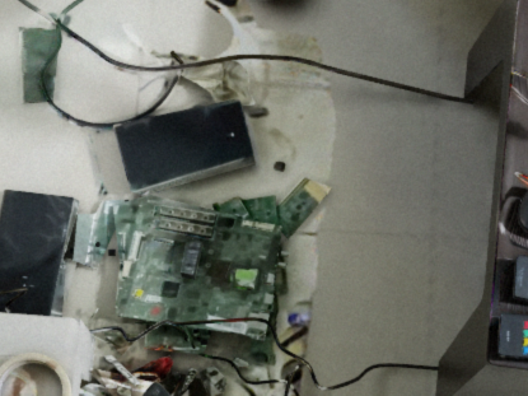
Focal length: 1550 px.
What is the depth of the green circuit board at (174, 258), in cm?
195.9
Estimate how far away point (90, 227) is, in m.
1.992
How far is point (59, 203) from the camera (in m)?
1.979
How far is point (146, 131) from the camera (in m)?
2.001
